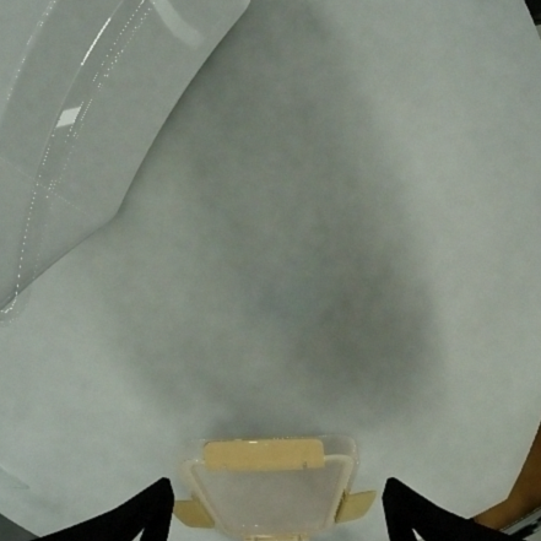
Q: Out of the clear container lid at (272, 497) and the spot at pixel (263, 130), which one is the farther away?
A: clear container lid at (272, 497)
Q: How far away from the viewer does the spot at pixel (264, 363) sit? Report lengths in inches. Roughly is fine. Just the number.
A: 5
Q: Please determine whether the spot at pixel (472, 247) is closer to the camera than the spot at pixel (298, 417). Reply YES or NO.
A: YES
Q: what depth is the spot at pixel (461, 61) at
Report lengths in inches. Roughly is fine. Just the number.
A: 3
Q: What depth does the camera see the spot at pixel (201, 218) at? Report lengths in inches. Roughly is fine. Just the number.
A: 4
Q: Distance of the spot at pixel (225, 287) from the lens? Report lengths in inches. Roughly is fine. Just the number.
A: 4
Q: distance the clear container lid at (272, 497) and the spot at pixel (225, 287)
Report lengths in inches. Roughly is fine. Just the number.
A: 6
